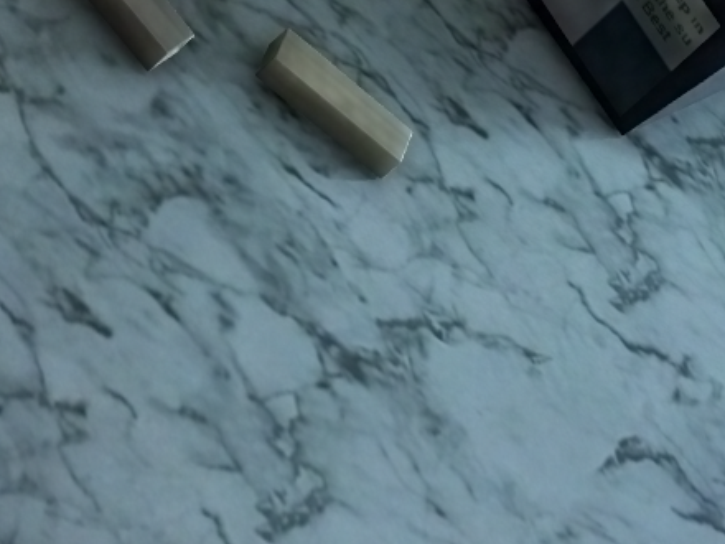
The wooden block @ (135, 28): less than 2m from camera? Write 1 for yes and 0 for no. 1
Estimate, in the real 3D scene, the distance from the spot at pixel (425, 286) to the wooden block @ (135, 28). 0.18m
Can you tell if the spot at pixel (384, 124) is more than 0.9m away from the camera? Write 1 for yes and 0 for no. 1
Is the camera more than 0.8m away from the spot at pixel (633, 363)? Write 1 for yes and 0 for no. 1
